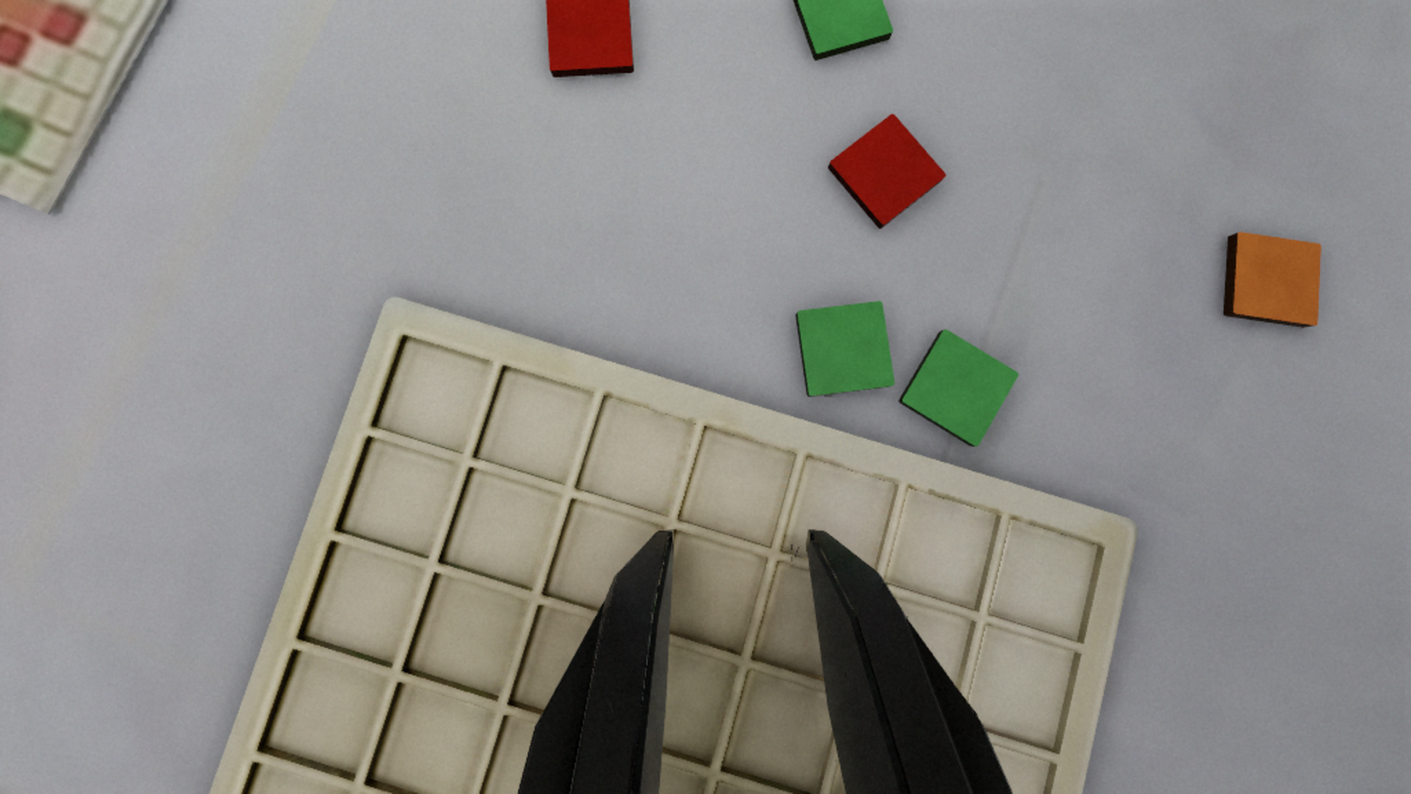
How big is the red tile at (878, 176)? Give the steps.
True size ≈ 2.6 cm
Endpoints: (853, 197), (920, 143)
Size in the image = √((920 − 853)² + (197 − 143)²) = 86 px
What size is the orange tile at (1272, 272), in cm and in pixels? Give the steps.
True size ≈ 2.6 cm
Endpoints: (1266, 322), (1278, 237)
Size in the image = √((1278 − 1266)² + (322 − 237)²) = 86 px
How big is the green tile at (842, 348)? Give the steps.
True size ≈ 2.5 cm
Endpoints: (800, 354), (888, 342)
Size in the image = √((888 − 800)² + (354 − 342)²) = 89 px
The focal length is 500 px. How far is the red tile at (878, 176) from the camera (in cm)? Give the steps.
Depth = focal length × true size ÷ size in the image = 500 × 2.6 ÷ 86 = 15.1 cm
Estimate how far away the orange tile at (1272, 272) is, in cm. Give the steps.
Depth = focal length × true size ÷ size in the image = 500 × 2.6 ÷ 86 = 15.1 cm
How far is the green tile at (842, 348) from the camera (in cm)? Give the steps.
Depth = focal length × true size ÷ size in the image = 500 × 2.5 ÷ 89 = 14.0 cm
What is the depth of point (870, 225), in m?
0.148
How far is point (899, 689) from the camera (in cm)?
6.7
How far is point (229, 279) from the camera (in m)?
0.144
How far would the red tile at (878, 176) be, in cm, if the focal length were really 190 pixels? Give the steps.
Depth = focal length × true size ÷ size in the image = 190 × 2.6 ÷ 86 = 5.7 cm
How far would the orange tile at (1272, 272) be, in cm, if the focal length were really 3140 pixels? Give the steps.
Depth = focal length × true size ÷ size in the image = 3140 × 2.6 ÷ 86 = 94.9 cm
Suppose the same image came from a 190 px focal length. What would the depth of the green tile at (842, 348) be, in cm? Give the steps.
Depth = focal length × true size ÷ size in the image = 190 × 2.5 ÷ 89 = 5.3 cm
